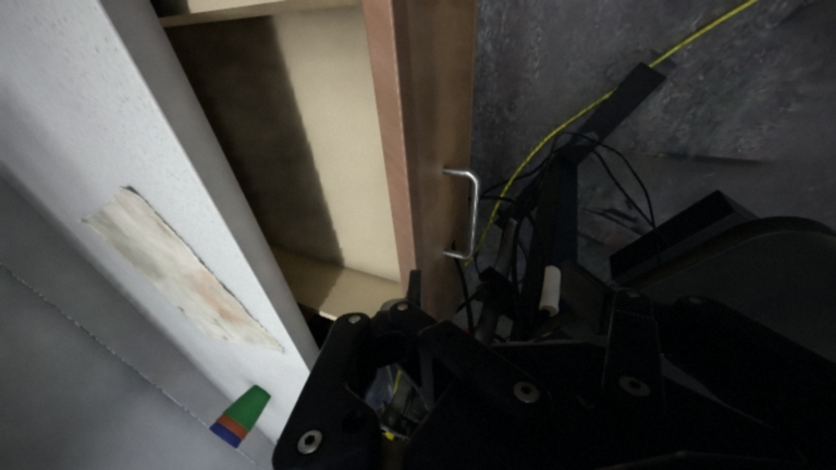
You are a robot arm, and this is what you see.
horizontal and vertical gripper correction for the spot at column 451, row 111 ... left by 1.3 centimetres; up by 10.3 centimetres
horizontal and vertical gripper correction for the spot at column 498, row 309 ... right by 3.9 centimetres; down by 8.6 centimetres
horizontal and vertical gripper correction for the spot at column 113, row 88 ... left by 28.4 centimetres; up by 11.6 centimetres
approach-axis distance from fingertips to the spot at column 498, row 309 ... 10.0 centimetres
